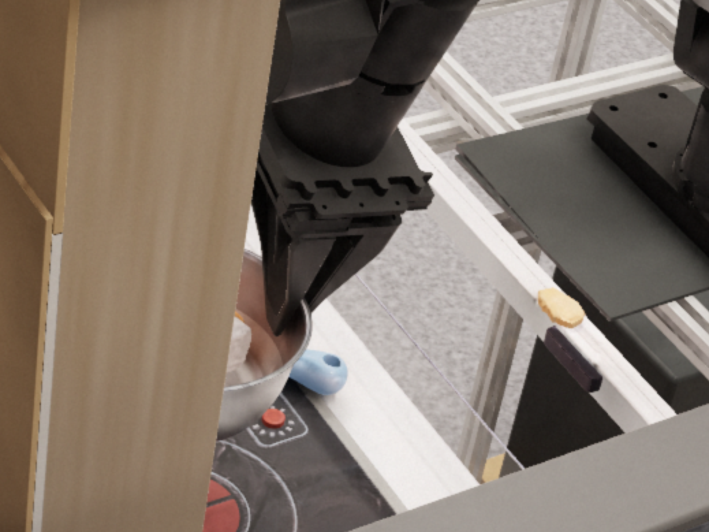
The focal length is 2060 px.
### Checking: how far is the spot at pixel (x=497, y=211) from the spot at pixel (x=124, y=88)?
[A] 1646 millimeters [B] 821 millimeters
A

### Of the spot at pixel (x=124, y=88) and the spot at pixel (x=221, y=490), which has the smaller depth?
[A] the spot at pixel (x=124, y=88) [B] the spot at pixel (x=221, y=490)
A

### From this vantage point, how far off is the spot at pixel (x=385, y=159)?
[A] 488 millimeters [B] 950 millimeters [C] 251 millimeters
B

